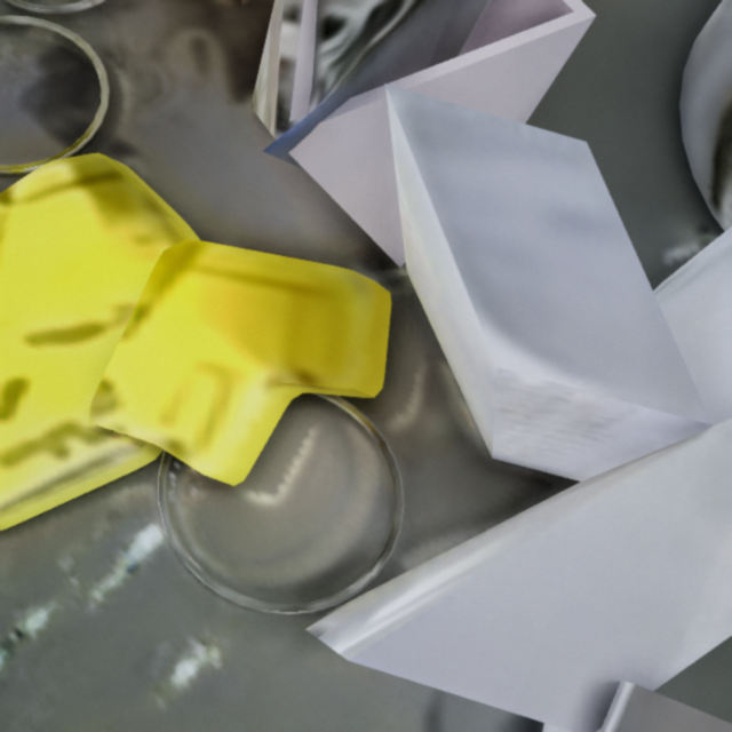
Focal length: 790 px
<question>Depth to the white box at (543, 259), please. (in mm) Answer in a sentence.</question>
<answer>The camera is separated from the white box at (543, 259) by 145 millimetres.</answer>
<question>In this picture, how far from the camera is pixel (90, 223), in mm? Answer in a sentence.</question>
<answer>From the viewpoint of this photo, pixel (90, 223) is 231 millimetres away.</answer>
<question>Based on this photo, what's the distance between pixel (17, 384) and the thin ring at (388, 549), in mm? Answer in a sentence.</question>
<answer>The distance separating pixel (17, 384) and the thin ring at (388, 549) is roughly 111 millimetres.</answer>
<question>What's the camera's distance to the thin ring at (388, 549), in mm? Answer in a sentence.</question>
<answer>The thin ring at (388, 549) lies at roughly 217 millimetres from the camera.</answer>
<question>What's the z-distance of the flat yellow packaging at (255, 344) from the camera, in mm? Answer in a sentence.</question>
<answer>The flat yellow packaging at (255, 344) lies at roughly 218 millimetres from the camera.</answer>
